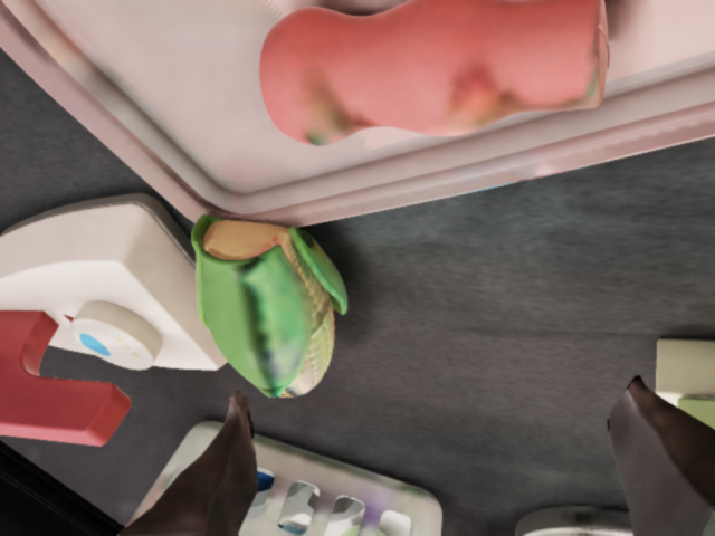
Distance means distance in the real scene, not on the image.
The Euclidean distance from the spot at pixel (479, 63) to the spot at pixel (426, 292) measures 5 inches.
The distance between the lens and the red wavy toy @ (485, 40) is 5 inches.
The straight-line distance between the red wavy toy @ (485, 40) and the spot at pixel (404, 441) is 10 inches.
The picture puts the spot at pixel (479, 63) at a depth of 5 inches.
Seen from the camera, of the spot at pixel (404, 441) and the spot at pixel (688, 235) the further one is the spot at pixel (404, 441).
The z-distance from the camera to the spot at pixel (426, 292) is 9 inches.
